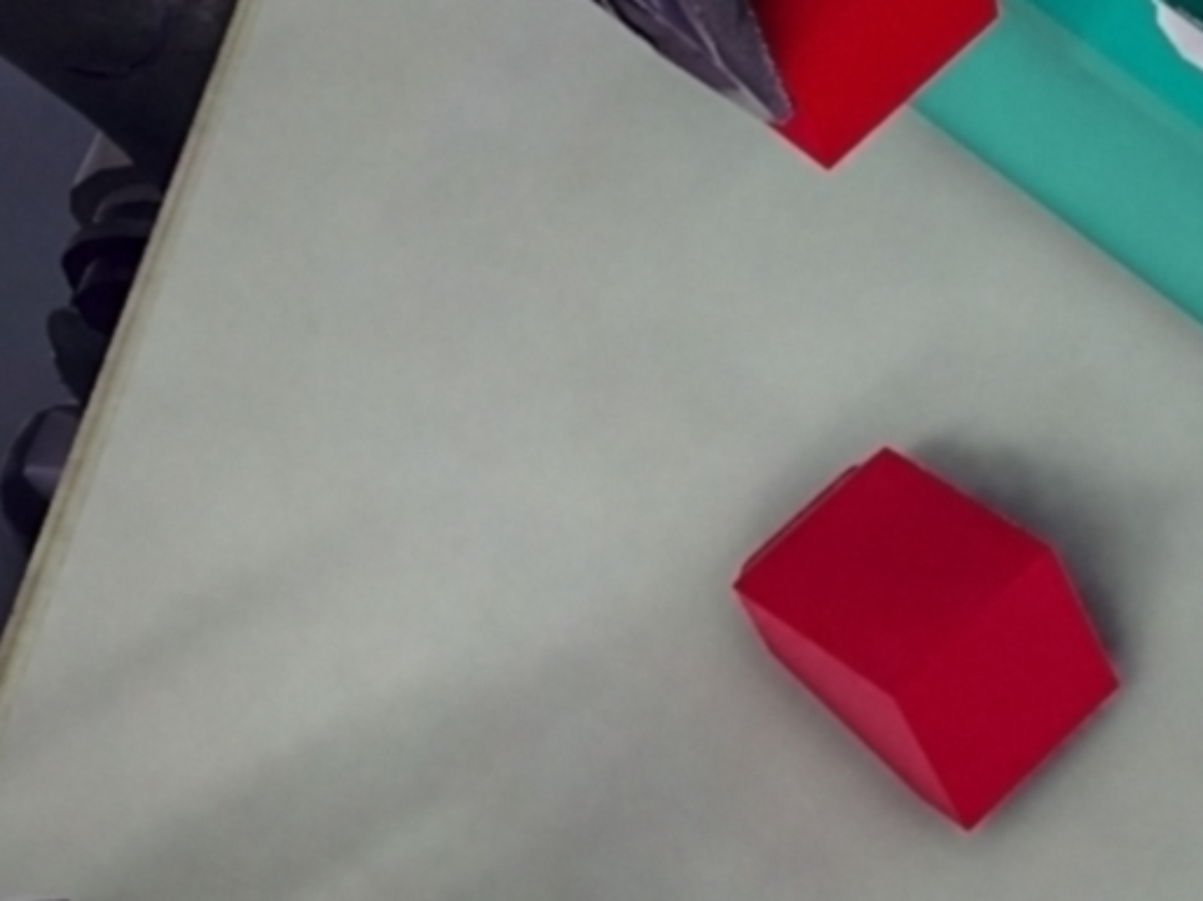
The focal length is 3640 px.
Would a 10 cm slot accommodate the large red block seen at column 930, row 663 widthwise? Reply YES or NO. YES
Tell me the distance from the viewpoint to the large red block seen at column 930, row 663. Use a full sentence. The distance between the lens and the large red block seen at column 930, row 663 is 50.4 cm.
